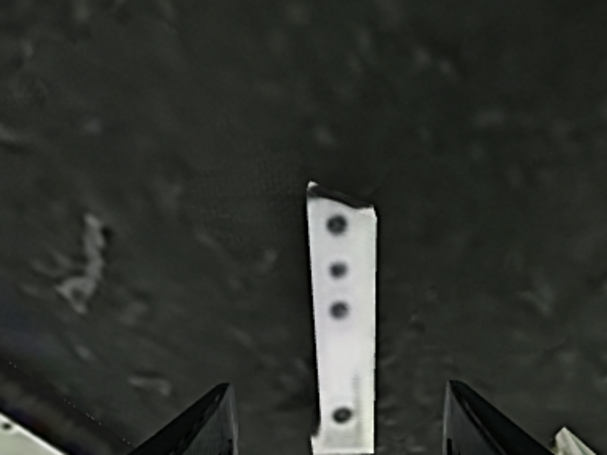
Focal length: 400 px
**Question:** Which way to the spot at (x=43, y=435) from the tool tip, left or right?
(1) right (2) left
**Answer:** 2

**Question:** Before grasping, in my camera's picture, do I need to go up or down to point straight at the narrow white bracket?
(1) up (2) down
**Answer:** 1

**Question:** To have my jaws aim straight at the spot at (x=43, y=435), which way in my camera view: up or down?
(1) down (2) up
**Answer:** 1

